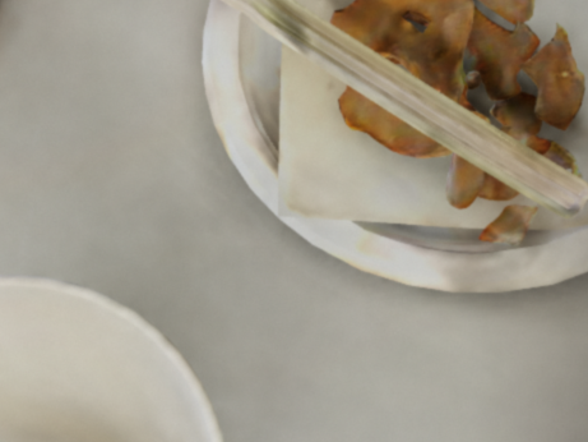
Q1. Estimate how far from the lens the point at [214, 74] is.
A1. 14.8 in

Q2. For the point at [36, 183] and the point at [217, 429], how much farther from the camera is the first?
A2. 5.8 in

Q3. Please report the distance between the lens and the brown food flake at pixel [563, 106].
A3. 14.6 in

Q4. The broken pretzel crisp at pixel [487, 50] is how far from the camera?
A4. 15.0 in

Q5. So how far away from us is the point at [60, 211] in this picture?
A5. 14.8 in

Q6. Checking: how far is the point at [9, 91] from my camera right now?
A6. 15.5 in

